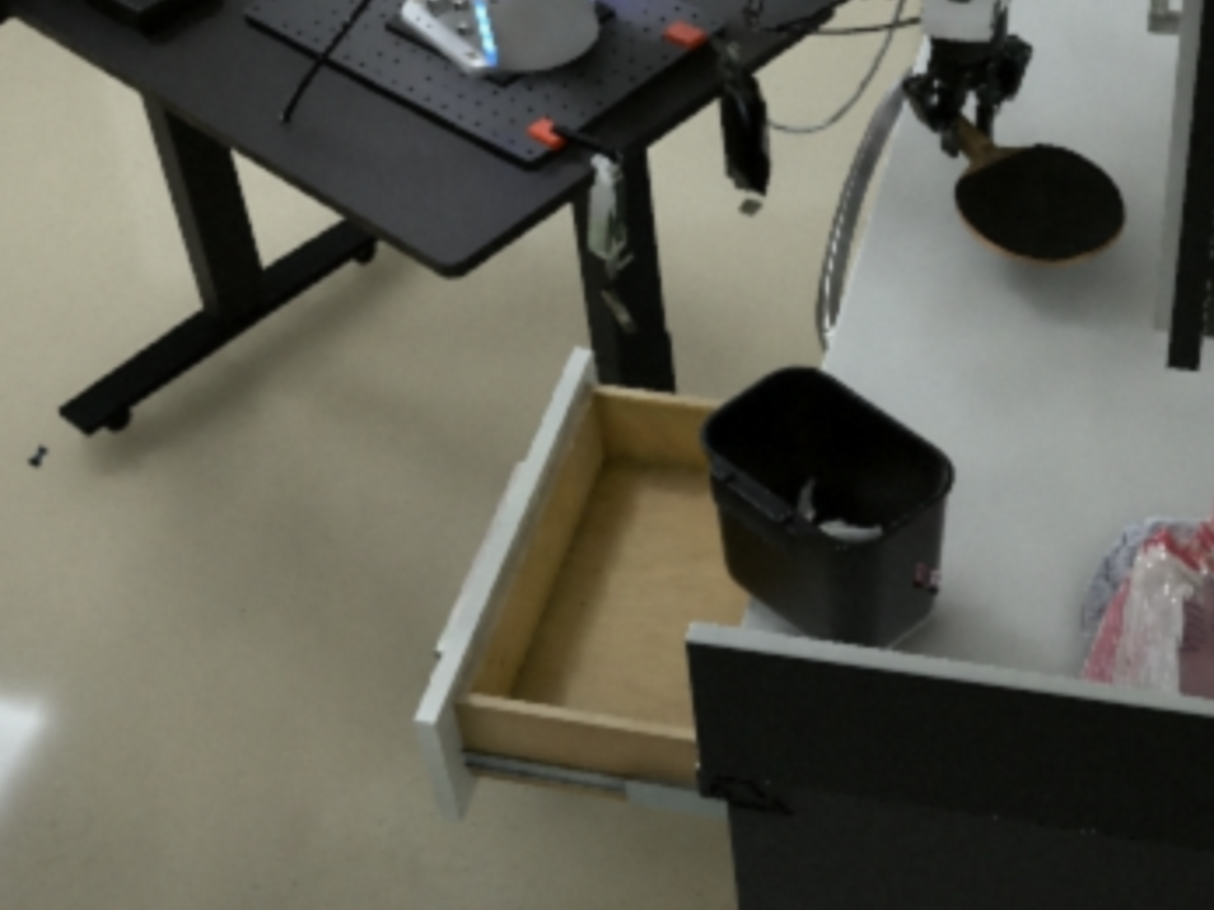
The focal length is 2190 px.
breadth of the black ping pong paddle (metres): 0.17
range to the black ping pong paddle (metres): 2.08
